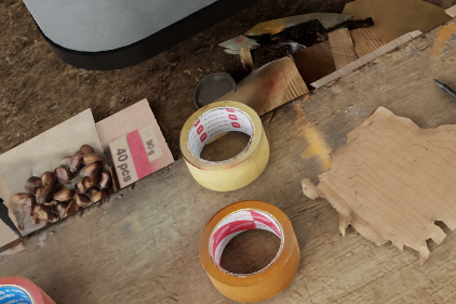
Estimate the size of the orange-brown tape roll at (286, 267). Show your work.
True size ≈ 11.1 cm
Opposite edges: (227, 205), (272, 296)
Size in the image = √((272 - 227)² + (296 - 205)²) = 102 px
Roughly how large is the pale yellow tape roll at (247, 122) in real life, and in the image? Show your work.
True size ≈ 10.9 cm
Opposite edges: (205, 106), (245, 184)
Size in the image = √((245 - 205)² + (184 - 106)²) = 88 px
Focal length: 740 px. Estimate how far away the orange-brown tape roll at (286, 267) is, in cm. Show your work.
Distance from the camera = focal length · true size / size in the image = 740 · 11.1 / 102 = 80.5 cm
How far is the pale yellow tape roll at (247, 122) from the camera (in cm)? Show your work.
Distance from the camera = focal length · true size / size in the image = 740 · 10.9 / 88 = 91.7 cm
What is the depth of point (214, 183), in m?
0.87
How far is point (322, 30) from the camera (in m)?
1.37
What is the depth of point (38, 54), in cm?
145.8
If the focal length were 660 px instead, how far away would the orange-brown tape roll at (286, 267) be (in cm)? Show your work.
Distance from the camera = focal length · true size / size in the image = 660 · 11.1 / 102 = 71.8 cm
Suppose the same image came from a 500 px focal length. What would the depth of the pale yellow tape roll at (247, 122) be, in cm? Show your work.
Distance from the camera = focal length · true size / size in the image = 500 · 10.9 / 88 = 61.9 cm
